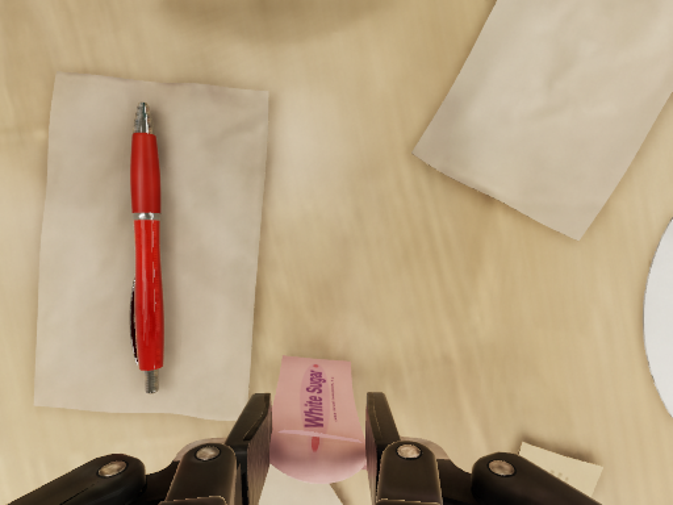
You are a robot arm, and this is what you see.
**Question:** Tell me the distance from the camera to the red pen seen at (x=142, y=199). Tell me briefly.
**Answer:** Looks like 18.2 centimetres.

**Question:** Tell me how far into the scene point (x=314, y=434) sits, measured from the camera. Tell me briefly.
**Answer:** Looks like 13.5 centimetres.

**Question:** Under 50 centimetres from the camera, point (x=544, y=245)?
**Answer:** yes

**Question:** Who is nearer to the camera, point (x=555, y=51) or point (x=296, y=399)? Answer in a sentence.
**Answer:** Point (x=296, y=399) is nearer the lens.

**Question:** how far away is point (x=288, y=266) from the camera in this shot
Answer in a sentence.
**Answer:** It's roughly 20.1 centimetres from the lens.

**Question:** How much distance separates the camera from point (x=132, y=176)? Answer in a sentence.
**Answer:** Point (x=132, y=176) sits about 18.2 centimetres away.

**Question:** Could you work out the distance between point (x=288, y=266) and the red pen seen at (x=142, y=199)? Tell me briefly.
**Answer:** approx 7.5 centimetres

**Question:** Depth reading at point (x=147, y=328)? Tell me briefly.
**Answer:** Roughly 18.5 centimetres.

